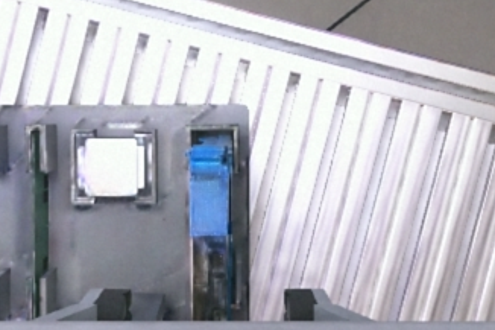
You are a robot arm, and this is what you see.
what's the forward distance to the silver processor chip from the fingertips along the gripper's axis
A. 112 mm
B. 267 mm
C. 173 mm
C

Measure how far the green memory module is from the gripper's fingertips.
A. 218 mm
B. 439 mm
A

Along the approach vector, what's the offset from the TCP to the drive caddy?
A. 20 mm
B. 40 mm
B

